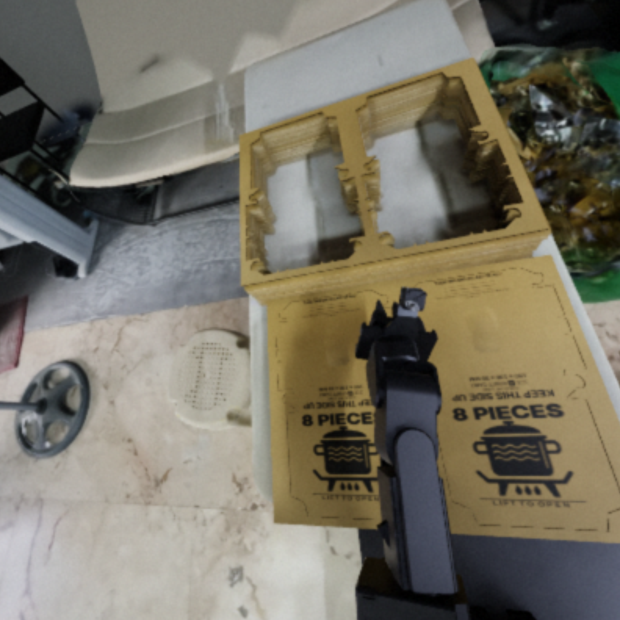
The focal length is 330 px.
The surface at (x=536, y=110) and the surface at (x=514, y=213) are 66.3 centimeters apart.
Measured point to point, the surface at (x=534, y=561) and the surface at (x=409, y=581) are 78.5 centimeters apart.
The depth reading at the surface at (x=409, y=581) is 35.2 centimeters.
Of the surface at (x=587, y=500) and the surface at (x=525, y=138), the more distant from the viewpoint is the surface at (x=525, y=138).
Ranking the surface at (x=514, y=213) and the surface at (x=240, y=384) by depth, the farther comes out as the surface at (x=240, y=384).
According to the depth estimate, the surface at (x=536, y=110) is 99.9 centimeters from the camera.
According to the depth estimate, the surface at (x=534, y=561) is 91.1 centimeters from the camera.
